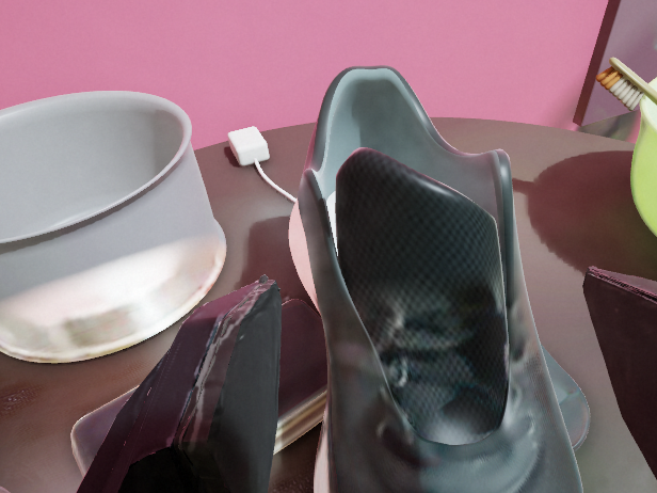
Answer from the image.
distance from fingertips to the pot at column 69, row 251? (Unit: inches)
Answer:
That's about 8.2 inches.
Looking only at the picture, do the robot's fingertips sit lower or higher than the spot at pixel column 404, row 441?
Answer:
In the picture, the robot's fingertips appear higher than the spot at pixel column 404, row 441.
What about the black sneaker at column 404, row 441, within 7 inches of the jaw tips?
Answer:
yes
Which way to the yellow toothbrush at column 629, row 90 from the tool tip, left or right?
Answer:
The yellow toothbrush at column 629, row 90? right.
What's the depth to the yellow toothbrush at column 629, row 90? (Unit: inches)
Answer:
Approximately 11.8 inches.
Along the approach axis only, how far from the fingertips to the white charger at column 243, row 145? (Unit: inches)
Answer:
Roughly 13.0 inches.
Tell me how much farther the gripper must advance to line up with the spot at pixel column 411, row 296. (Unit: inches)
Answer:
Estimated 1.5 inches.
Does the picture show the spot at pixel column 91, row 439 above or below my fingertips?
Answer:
In the picture, the spot at pixel column 91, row 439 is below the fingertips.
